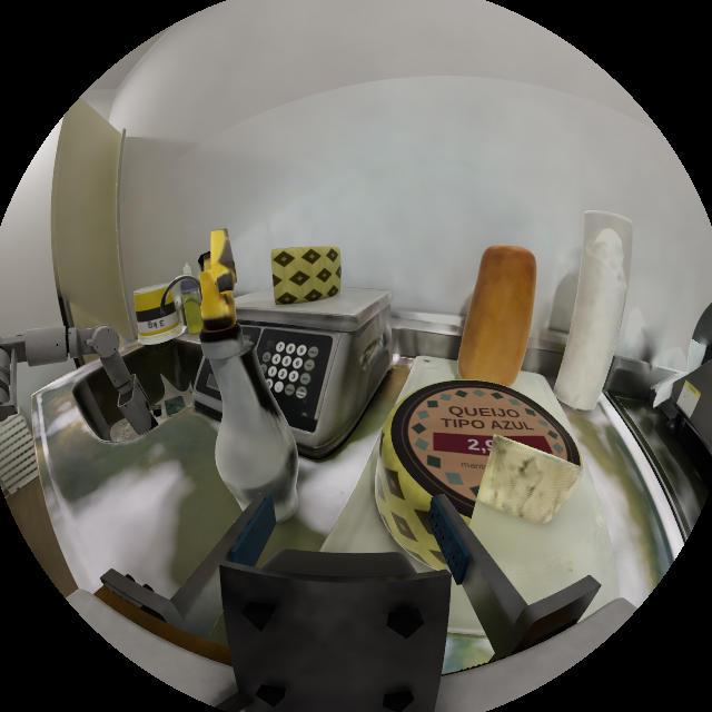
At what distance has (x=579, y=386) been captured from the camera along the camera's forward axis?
1.181 feet

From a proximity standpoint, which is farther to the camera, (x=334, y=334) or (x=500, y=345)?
(x=500, y=345)

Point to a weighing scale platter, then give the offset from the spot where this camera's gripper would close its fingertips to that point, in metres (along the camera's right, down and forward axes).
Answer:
(352, 307), offset (-0.003, -0.156, 0.252)

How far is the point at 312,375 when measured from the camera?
33.4 centimetres

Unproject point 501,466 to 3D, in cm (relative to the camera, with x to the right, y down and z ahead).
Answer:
(13.7, 10.4, 20.5)

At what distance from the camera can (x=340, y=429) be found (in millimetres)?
331

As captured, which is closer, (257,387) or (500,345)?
(257,387)

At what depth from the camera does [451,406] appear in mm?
243

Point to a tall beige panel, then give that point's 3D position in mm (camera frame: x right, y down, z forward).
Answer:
(99,276), at (-1305, -405, 824)

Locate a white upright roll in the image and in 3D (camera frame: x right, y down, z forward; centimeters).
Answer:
[596, 354], at (42.7, -0.3, 32.4)

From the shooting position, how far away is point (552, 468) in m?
0.168

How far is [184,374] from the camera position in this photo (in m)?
0.798

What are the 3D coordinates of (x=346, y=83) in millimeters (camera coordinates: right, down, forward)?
(-24, -682, 398)

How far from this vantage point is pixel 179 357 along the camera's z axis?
2.560 ft

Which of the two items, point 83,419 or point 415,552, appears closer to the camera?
point 415,552

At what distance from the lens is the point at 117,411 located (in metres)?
0.609

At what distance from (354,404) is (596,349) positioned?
436 mm

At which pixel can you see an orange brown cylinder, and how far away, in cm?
(496,283), 36.3 cm

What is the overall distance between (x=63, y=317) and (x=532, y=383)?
156.4cm

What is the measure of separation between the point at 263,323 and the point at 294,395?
147 mm

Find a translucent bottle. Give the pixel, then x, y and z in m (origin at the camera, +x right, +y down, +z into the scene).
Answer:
[244, 467], at (-0.094, 0.094, 0.191)

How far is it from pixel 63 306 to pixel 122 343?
1.871 ft
